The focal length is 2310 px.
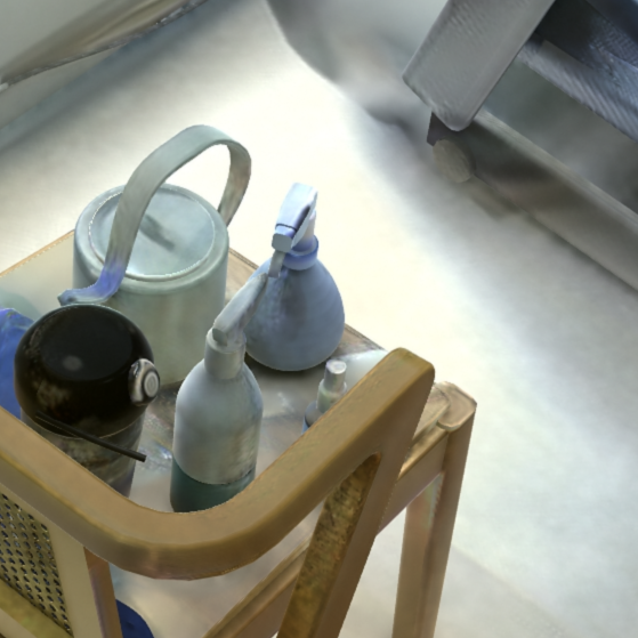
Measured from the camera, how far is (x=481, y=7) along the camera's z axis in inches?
94.84

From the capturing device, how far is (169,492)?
6.032ft

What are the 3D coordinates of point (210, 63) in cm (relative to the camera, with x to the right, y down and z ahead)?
(-12.8, -30.3, 273.3)

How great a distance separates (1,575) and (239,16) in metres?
1.230

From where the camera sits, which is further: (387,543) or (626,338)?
(626,338)

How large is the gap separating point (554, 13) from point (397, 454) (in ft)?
3.119

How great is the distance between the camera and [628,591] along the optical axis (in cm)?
228.1

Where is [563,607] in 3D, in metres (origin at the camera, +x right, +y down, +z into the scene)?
(0.239, 0.283, 2.261)

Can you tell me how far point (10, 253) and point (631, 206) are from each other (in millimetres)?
708

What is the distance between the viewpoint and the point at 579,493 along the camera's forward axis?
2.357 m

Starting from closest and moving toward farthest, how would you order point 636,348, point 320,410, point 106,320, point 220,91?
point 106,320, point 320,410, point 636,348, point 220,91

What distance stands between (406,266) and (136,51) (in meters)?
0.448

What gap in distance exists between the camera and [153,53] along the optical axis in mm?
2735

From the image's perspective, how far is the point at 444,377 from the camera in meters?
2.443

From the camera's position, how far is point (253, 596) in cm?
178.9

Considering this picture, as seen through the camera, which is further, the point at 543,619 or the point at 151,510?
the point at 543,619

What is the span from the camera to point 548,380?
2.454m

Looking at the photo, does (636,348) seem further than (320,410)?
Yes

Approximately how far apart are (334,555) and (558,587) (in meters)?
0.732

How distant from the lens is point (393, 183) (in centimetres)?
262.8

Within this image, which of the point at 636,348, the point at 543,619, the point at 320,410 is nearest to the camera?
the point at 320,410

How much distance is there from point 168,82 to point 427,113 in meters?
0.306

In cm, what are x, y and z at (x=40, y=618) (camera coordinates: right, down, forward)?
(-20.4, 21.9, 168.8)
